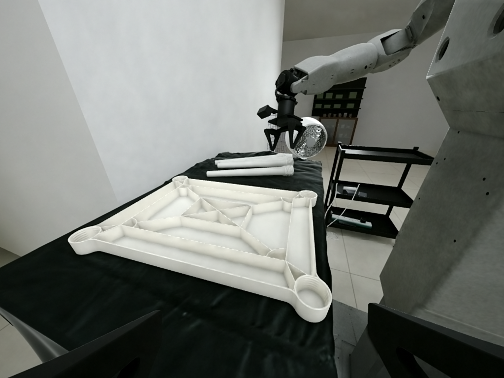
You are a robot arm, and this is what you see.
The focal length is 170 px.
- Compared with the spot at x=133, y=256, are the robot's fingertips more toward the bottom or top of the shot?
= bottom
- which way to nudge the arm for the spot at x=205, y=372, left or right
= left
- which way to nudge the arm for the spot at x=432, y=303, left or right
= right
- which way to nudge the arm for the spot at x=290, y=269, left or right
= right
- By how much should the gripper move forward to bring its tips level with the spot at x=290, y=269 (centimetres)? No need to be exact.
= 26
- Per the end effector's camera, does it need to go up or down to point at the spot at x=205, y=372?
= down
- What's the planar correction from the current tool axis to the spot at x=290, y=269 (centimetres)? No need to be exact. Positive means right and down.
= 7, 11
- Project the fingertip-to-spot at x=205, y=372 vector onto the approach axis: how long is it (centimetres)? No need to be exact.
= 14
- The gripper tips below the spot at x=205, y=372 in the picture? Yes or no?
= no
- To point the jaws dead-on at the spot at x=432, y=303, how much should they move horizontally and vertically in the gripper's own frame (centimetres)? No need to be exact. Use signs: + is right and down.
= 28, 13
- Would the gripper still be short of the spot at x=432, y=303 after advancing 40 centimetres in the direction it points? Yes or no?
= no
